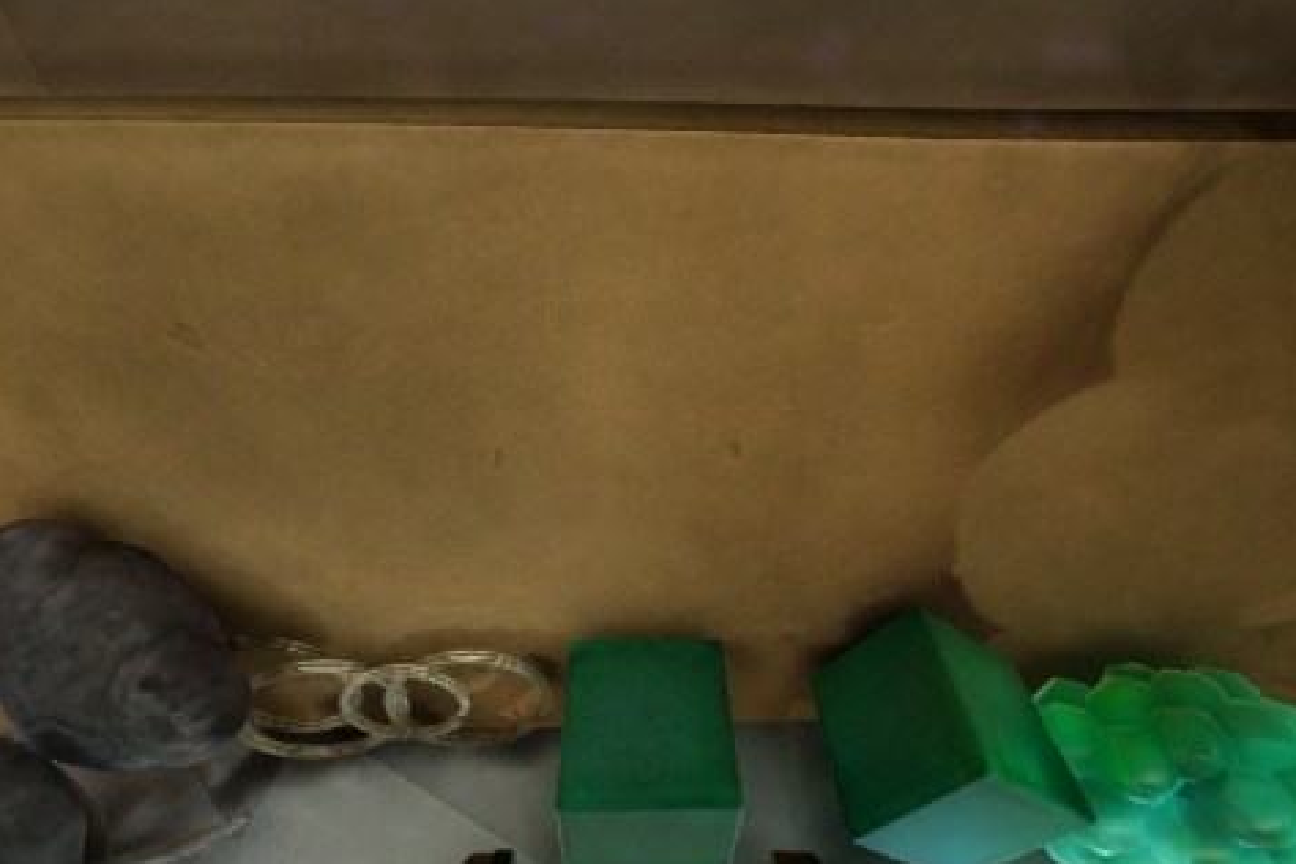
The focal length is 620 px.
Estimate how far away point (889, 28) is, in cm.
7.3
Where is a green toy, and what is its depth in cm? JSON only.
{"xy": [1198, 745], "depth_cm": 10.0}
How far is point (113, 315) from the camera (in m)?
0.083
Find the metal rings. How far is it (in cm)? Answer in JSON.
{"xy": [419, 665], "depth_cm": 11.9}
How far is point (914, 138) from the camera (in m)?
0.068
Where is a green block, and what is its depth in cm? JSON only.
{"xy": [668, 805], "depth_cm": 9.7}
